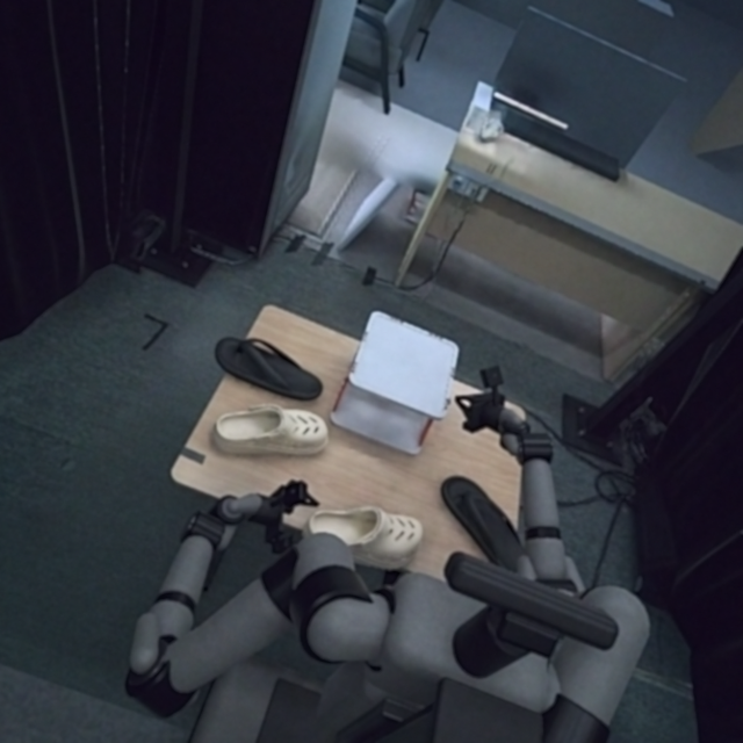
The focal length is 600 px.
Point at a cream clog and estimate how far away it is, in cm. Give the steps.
Location: (297, 437)
Edge pixels: (212, 428), (327, 430)
Size in the image = √((327 - 212)² + (430 - 428)²) = 115 px
Actual size ≈ 25.6 cm
Depth = focal length × actual size / size in the image = 600 × 25.6 / 115 = 133.6 cm
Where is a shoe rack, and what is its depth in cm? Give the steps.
Location: (387, 367)
Edge pixels: (376, 443), (420, 329)
Size in the image = √((420 - 376)² + (443 - 329)²) = 122 px
Actual size ≈ 31.0 cm
Depth = focal length × actual size / size in the image = 600 × 31.0 / 122 = 152.5 cm
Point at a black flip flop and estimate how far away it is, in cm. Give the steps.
Location: (267, 374)
Edge pixels: (216, 345), (322, 390)
Size in the image = √((322 - 216)² + (390 - 345)²) = 115 px
Actual size ≈ 28.7 cm
Depth = focal length × actual size / size in the image = 600 × 28.7 / 115 = 149.7 cm
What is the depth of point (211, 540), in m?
1.052
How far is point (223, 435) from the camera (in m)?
1.316
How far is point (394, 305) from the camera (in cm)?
280.7
